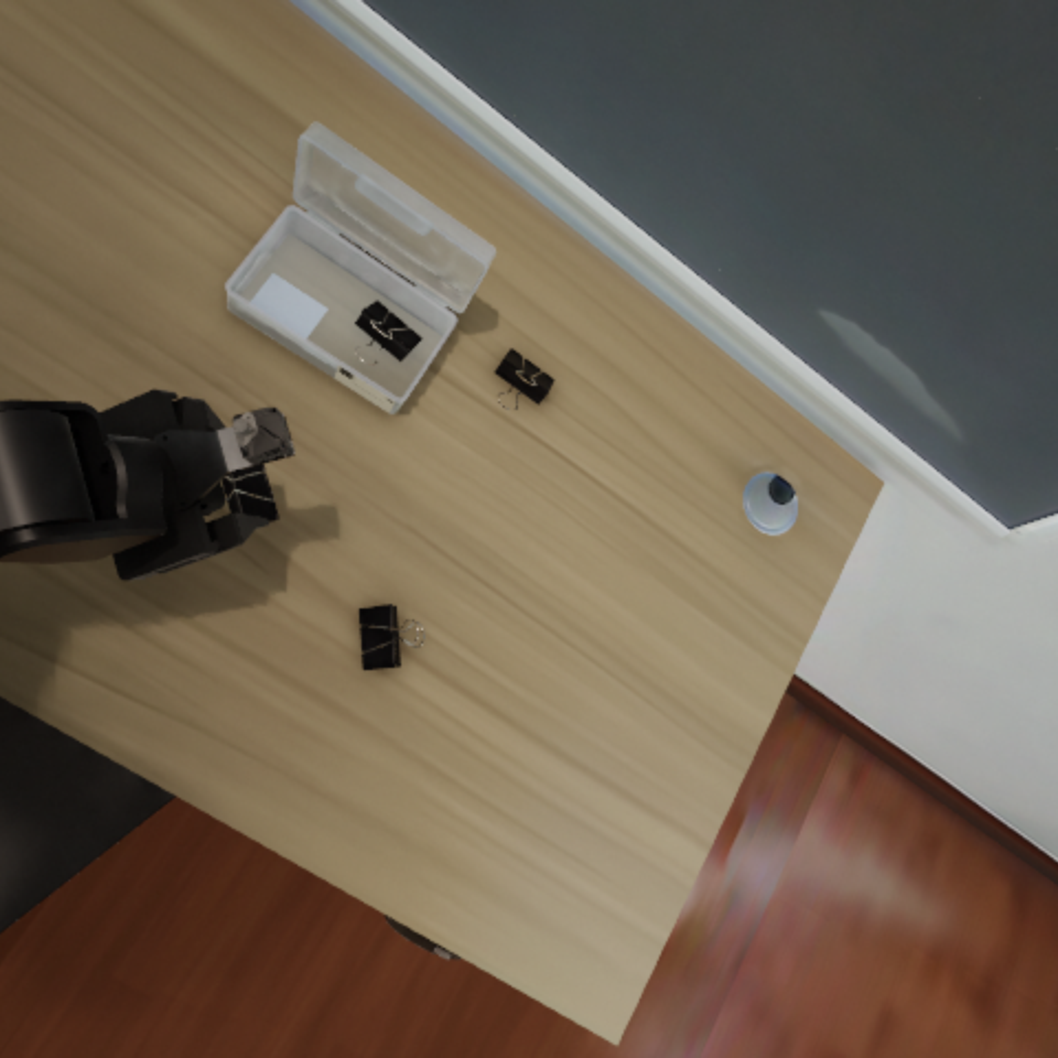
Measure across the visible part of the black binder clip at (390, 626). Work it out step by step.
Real span ≈ 5.0 cm
Edges: (389, 604), (393, 667)
Span in pixels = √((393 - 389)² + (667 - 604)²) = 63 px
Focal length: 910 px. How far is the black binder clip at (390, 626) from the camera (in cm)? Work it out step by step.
Distance = focal length × real span / span in pixels = 910 × 5.0 / 63 = 72.2 cm
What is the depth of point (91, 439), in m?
0.486
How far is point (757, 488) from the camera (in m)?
0.907
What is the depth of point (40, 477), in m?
0.443
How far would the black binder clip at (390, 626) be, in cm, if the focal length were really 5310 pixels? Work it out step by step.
Distance = focal length × real span / span in pixels = 5310 × 5.0 / 63 = 421.4 cm
